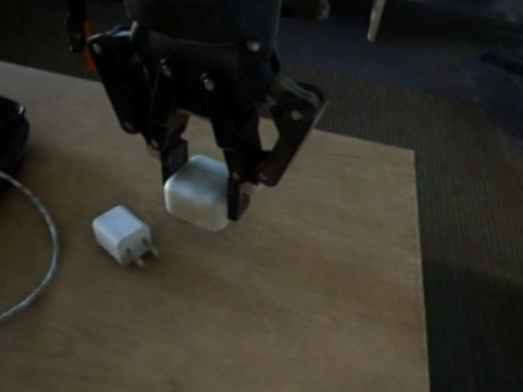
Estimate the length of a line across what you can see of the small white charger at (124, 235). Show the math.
True span ≈ 3.7 cm
Edge pixels: (102, 214), (142, 253)
Apparent span = √((142 - 102)² + (253 - 214)²) = 56 px
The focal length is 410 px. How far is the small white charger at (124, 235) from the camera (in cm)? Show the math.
Depth = focal length · true span / apparent span = 410 · 3.7 / 56 = 27.1 cm
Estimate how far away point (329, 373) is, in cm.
24.9
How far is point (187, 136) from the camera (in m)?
0.40
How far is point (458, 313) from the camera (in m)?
1.21
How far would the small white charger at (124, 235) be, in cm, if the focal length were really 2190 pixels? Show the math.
Depth = focal length · true span / apparent span = 2190 · 3.7 / 56 = 144.7 cm
